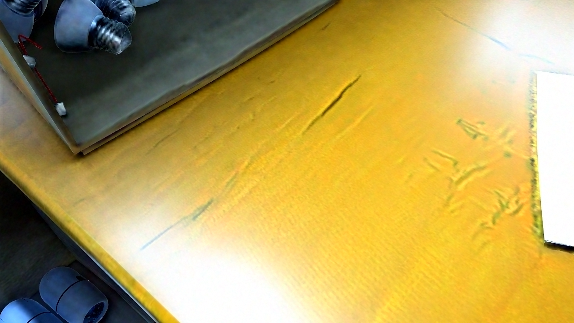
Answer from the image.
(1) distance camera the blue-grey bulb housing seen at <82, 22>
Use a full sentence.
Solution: From where the picture was taken, the blue-grey bulb housing seen at <82, 22> is about 39.5 cm away.
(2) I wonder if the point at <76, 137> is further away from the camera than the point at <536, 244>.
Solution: Yes.
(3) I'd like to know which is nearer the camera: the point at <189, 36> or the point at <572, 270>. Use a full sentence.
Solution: Out of the point at <189, 36> and the point at <572, 270>, closest to the camera is the point at <572, 270>.
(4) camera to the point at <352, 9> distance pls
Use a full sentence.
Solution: From the lens, the point at <352, 9> is about 45.9 cm away.
